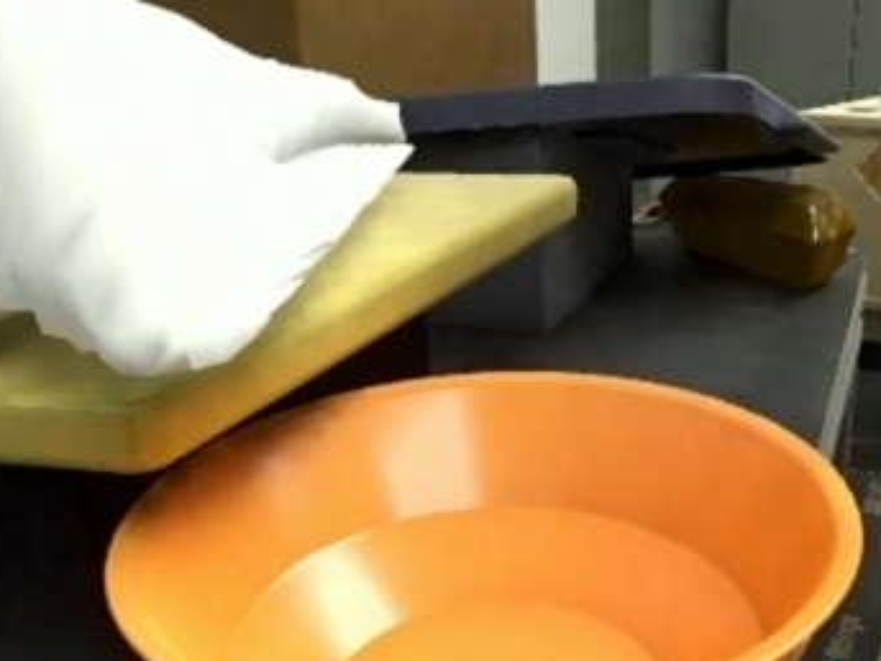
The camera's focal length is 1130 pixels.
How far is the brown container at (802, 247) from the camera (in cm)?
64.8
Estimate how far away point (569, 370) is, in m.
0.51
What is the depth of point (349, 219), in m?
0.32
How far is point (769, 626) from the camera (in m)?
0.27
